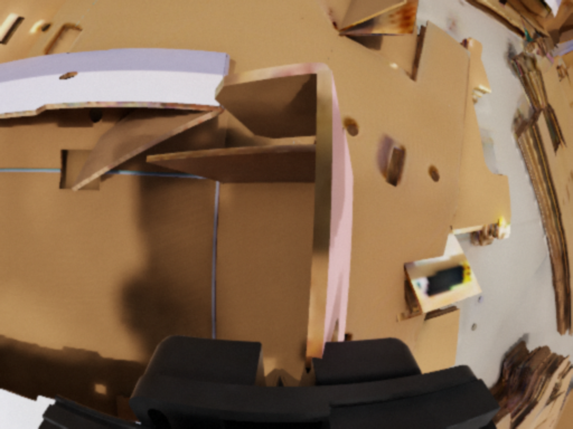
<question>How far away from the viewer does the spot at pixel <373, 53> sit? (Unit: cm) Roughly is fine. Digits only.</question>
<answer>24</answer>
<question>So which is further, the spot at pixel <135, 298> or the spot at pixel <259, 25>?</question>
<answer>spot at pixel <259, 25></answer>
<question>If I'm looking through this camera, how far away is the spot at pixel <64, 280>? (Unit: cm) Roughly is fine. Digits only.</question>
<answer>16</answer>
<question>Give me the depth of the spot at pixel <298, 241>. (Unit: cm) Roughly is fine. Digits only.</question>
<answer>18</answer>
